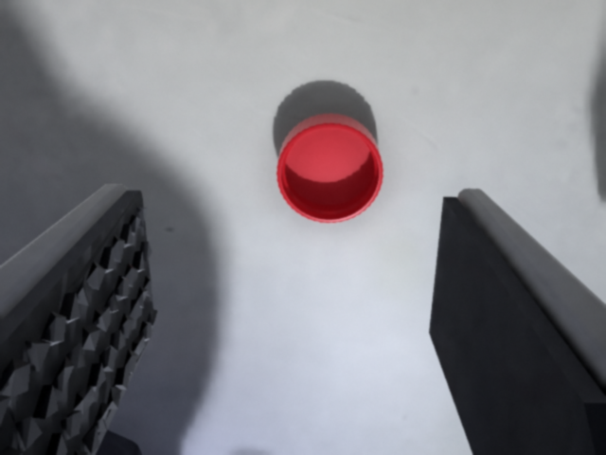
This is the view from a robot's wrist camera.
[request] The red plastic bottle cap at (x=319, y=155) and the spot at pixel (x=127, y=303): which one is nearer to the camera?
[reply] The spot at pixel (x=127, y=303)
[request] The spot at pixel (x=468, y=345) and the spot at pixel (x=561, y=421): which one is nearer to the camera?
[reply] The spot at pixel (x=561, y=421)
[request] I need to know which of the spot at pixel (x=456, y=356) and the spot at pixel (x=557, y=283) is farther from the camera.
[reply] The spot at pixel (x=456, y=356)
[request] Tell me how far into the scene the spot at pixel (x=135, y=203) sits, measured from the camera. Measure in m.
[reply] 0.085m
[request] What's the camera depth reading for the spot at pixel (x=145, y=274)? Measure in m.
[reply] 0.091m
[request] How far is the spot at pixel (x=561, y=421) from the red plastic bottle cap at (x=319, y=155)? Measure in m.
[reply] 0.131m
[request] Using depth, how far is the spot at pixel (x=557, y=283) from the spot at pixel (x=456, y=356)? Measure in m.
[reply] 0.024m
